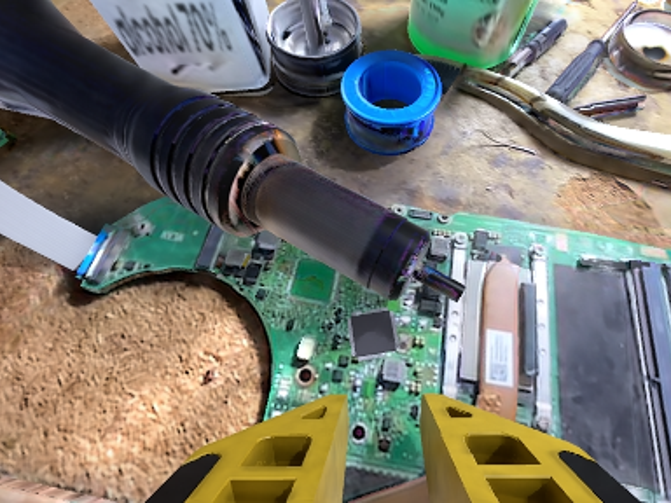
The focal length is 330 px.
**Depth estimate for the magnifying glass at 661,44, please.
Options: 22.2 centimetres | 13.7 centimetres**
13.7 centimetres

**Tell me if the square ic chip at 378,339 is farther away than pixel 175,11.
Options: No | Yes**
No

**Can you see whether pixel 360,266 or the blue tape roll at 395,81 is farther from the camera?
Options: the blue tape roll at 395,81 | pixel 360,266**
the blue tape roll at 395,81

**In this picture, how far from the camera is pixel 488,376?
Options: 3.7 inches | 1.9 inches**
3.7 inches

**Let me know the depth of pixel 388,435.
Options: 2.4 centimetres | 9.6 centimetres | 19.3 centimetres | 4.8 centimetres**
9.6 centimetres

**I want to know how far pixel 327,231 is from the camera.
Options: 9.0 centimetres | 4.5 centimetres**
9.0 centimetres

